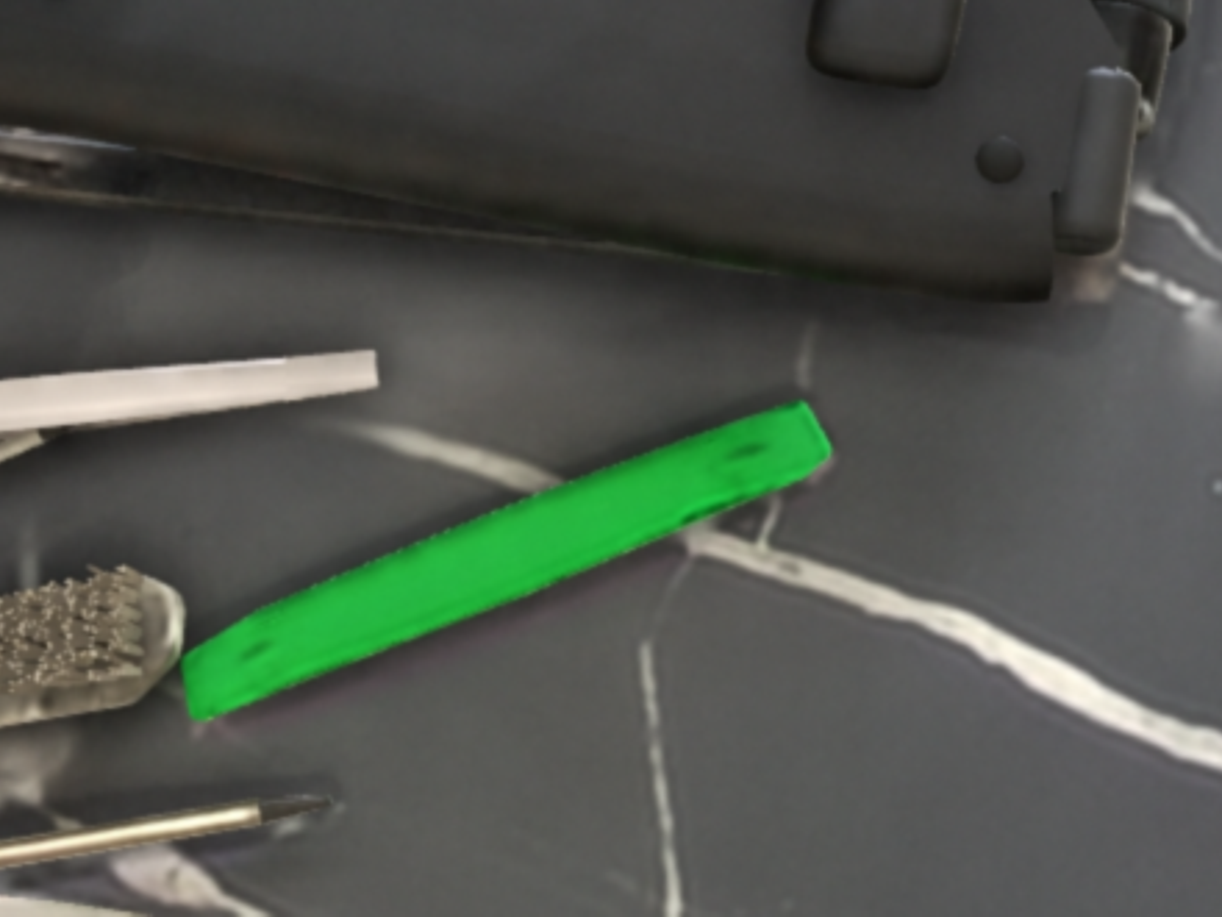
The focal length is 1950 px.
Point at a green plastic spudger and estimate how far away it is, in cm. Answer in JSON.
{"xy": [590, 532], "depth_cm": 25.4}
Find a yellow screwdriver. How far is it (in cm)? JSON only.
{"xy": [159, 832], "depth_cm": 24.4}
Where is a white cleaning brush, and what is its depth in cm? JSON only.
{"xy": [20, 643], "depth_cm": 24.2}
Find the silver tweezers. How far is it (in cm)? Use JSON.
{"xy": [198, 390], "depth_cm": 25.8}
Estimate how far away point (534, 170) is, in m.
0.237
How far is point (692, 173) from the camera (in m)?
0.234
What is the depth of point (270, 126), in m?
0.241
